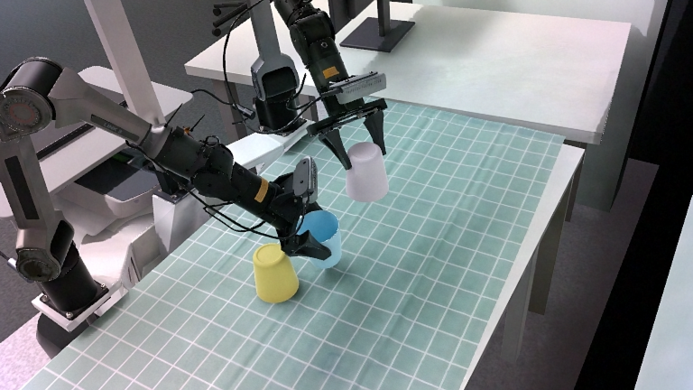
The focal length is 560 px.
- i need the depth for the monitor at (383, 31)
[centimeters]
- 169.2 centimeters
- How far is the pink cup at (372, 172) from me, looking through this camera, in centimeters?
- 91.9 centimeters
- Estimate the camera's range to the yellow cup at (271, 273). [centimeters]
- 91.9 centimeters
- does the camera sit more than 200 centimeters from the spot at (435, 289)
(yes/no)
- no
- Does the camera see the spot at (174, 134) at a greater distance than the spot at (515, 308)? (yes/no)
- no
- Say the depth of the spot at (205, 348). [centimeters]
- 90.0 centimeters
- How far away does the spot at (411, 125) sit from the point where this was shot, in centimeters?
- 133.6 centimeters
